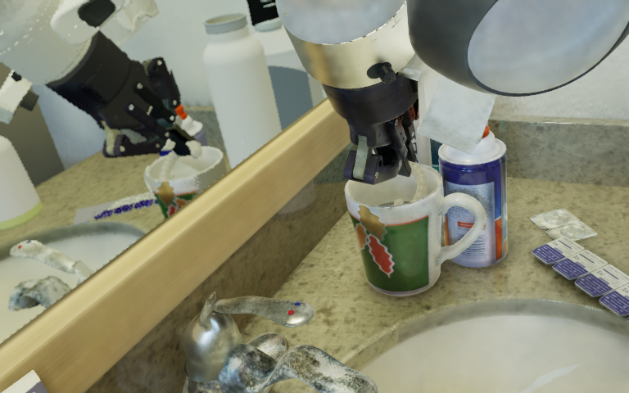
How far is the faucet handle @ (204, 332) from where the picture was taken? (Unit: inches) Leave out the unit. 17.3
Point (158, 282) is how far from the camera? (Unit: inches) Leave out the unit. 18.4
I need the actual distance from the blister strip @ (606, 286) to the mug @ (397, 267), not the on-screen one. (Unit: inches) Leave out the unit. 7.4
